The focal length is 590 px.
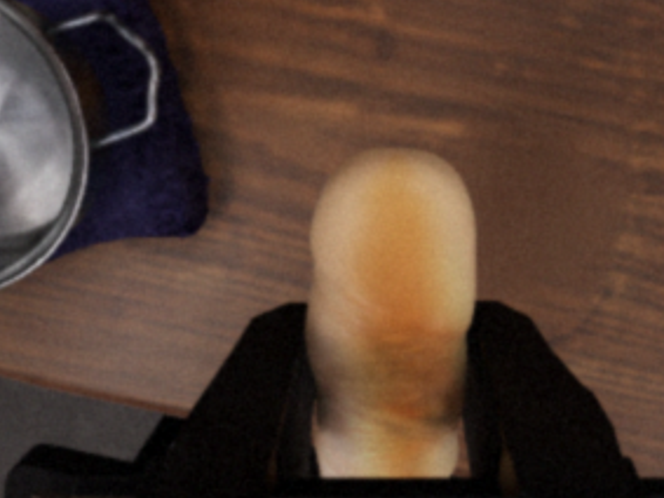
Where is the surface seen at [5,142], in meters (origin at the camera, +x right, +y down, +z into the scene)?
(-0.112, -0.038, 0.210)

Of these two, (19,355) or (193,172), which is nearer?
(193,172)

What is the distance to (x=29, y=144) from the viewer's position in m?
0.209

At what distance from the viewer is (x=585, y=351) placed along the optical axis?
9.29 inches

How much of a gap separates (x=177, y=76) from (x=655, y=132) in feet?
0.586

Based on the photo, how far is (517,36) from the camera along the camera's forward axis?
19.9 centimetres

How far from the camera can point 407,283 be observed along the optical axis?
101 millimetres

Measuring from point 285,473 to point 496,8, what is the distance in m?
0.169

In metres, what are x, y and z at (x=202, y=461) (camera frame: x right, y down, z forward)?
(-0.018, 0.030, 0.094)

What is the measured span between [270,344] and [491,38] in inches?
5.69

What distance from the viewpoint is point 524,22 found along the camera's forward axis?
0.197 metres

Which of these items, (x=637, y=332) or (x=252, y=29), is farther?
(x=637, y=332)

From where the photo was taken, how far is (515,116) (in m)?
0.209

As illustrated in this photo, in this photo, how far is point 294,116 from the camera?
0.717 ft

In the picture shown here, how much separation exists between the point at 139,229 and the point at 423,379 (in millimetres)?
141

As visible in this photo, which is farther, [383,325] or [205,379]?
[205,379]

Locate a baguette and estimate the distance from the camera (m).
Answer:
[402, 276], 0.101 m

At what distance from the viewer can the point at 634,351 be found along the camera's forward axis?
0.766 feet
